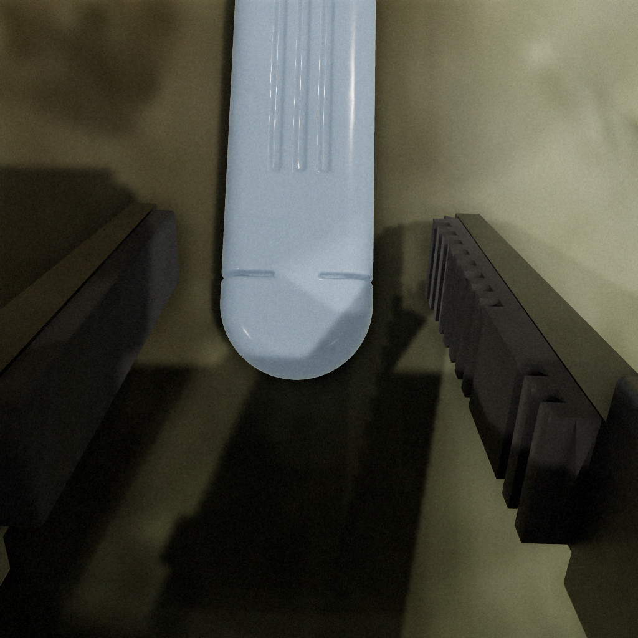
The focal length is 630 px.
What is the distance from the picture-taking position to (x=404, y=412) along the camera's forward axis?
10.3 cm

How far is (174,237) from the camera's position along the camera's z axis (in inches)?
3.72

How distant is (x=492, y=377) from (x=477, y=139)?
65 millimetres

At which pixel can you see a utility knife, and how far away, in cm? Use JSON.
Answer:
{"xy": [273, 197], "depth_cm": 9.7}

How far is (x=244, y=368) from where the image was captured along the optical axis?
0.104m

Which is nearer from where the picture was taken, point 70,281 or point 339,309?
point 70,281

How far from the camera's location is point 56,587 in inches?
3.81

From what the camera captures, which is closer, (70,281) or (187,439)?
(70,281)

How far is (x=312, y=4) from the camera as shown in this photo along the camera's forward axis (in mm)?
102

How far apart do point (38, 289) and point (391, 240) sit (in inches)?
2.40

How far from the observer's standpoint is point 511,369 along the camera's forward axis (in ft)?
0.179

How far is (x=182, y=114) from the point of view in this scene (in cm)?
11.2

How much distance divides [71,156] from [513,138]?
0.077m

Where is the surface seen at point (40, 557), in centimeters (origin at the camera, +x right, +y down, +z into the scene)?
(-4.3, 3.7, 9.8)

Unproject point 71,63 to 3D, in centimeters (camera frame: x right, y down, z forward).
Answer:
(-4.4, -4.6, 11.3)

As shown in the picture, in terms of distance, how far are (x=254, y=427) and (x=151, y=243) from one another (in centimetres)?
3.6

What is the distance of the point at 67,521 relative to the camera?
0.099 m

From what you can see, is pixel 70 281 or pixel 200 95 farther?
pixel 200 95
